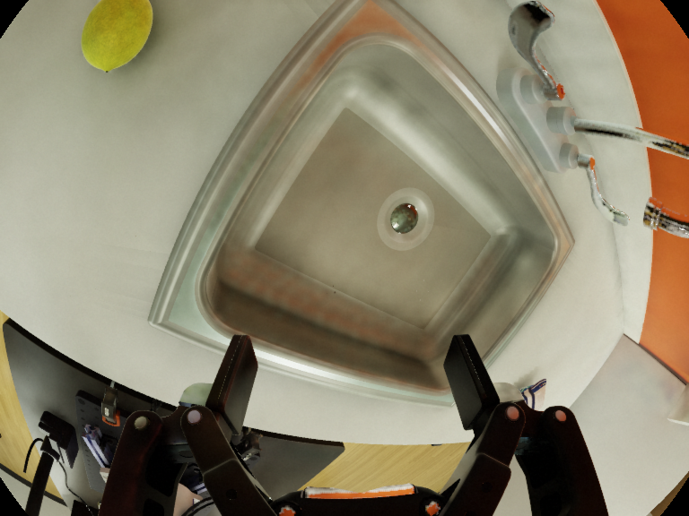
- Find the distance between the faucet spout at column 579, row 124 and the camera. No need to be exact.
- 19 cm
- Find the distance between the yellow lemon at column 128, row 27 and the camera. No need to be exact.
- 9 cm
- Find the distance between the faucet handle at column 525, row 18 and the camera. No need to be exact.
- 12 cm
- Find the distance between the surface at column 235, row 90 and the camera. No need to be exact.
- 17 cm
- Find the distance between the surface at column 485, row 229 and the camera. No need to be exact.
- 43 cm
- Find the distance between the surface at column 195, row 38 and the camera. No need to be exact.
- 14 cm
